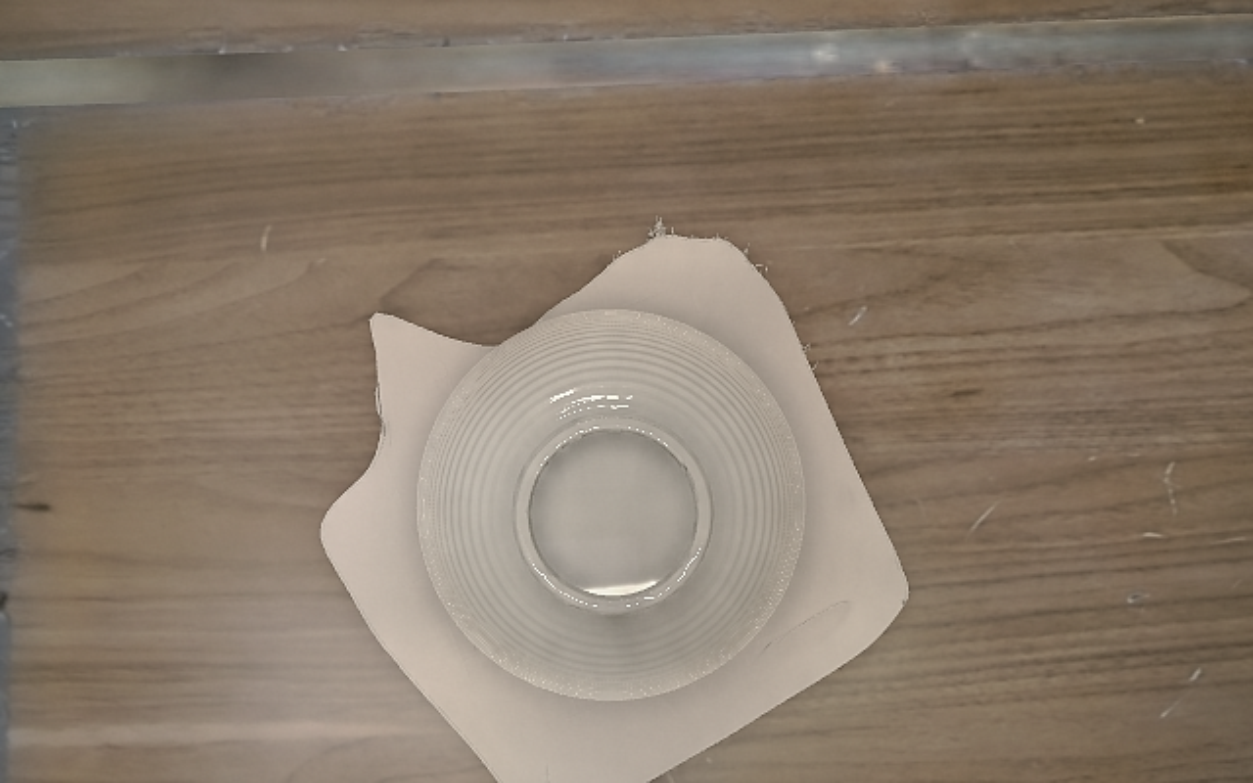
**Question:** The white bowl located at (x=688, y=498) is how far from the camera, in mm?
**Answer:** About 251 mm.

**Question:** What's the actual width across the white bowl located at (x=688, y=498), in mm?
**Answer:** About 128 mm.

